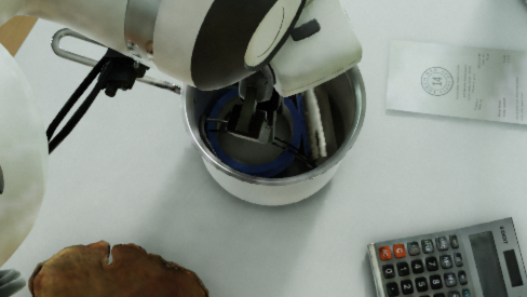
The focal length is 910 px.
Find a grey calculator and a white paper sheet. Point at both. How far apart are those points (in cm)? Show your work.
Grey calculator: pixel (416, 269), depth ≈ 87.9 cm
White paper sheet: pixel (490, 88), depth ≈ 94.8 cm
Offset in the image plane ≈ 20.5 cm
Depth offset = 94.8 − 87.9 = 6.9 cm
Straight-line distance = √(offset in the image plane² + depth offset²) = √(20.5² + 6.9²) = 21.6 cm
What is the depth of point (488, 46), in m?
0.96
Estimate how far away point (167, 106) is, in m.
0.96
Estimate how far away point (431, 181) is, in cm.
92.2
